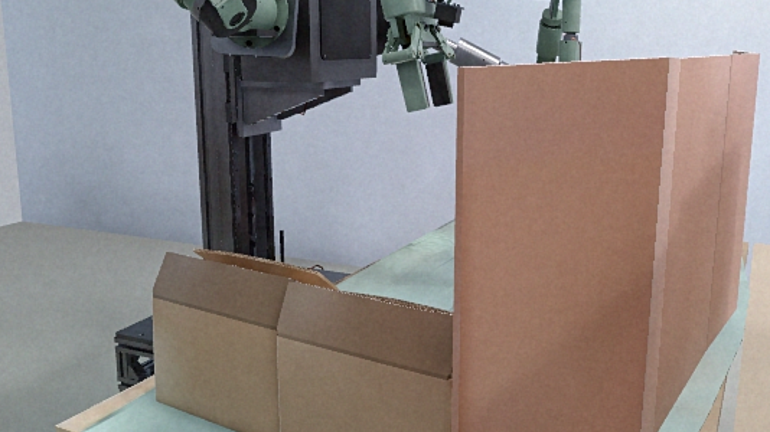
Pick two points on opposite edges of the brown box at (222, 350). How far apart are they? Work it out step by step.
True size ≈ 19.5 cm
Edge pixels: (198, 417), (257, 257)
Apparent size = √((257 − 198)² + (417 − 257)²) = 171 px
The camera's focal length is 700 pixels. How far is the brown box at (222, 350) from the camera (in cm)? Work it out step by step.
Depth = focal length × true size / apparent size = 700 × 19.5 / 171 = 79.8 cm
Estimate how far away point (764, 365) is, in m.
0.964
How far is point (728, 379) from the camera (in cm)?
204.1
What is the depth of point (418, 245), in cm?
153.3
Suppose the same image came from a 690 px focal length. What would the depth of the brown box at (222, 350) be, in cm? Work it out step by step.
Depth = focal length × true size / apparent size = 690 × 19.5 / 171 = 78.7 cm
